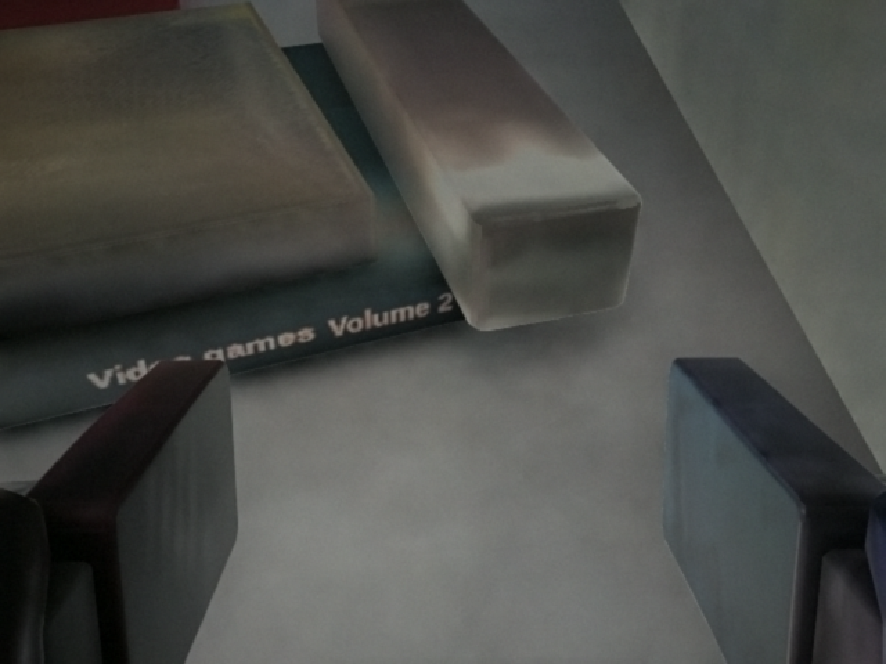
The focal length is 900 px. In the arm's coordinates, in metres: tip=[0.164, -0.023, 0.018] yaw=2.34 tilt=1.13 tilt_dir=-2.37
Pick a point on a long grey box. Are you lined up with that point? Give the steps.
Long grey box: pixel (499, 251)
Where the gripper would land if lowered vertically: below the image
Offset right in the image ≈ 0.009 m
Offset up in the image ≈ 0.067 m
Image right, in the arm's axes = (cos(yaw), sin(yaw)) = (cos(2.34), sin(2.34)) = (-0.696, 0.718)
Image up, in the arm's axes = (-sin(yaw), cos(yaw)) = (-0.718, -0.696)
Move = offset right × image right + offset up × image up = 0.009 × (-0.696, 0.718) + 0.067 × (-0.718, -0.696) = (-0.054, -0.040) m
Target = tip + move = (0.164, -0.023) + (-0.054, -0.040) = (0.110, -0.063) m
Length of the move = √((-0.054)² + (-0.040)²) = 0.067 m
Lined up (within 0.02 m)? 0.067 ≥ 0.02, so no
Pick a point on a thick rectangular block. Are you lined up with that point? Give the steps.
Thick rectangular block: pixel (191, 209)
Where the gripper would land if lowered vertically: below the image
Offset right in the image ≈ -0.052 m
Offset up in the image ≈ 0.083 m
Image right, in the arm's axes = (cos(yaw), sin(yaw)) = (cos(2.34), sin(2.34)) = (-0.696, 0.718)
Image up, in the arm's axes = (-sin(yaw), cos(yaw)) = (-0.718, -0.696)
Move = offset right × image right + offset up × image up = -0.052 × (-0.696, 0.718) + 0.083 × (-0.718, -0.696) = (-0.023, -0.095) m
Target = tip + move = (0.164, -0.023) + (-0.023, -0.095) = (0.141, -0.118) m
Length of the move = √((-0.023)² + (-0.095)²) = 0.098 m
Lined up (within 0.02 m)? 0.098 ≥ 0.02, so no
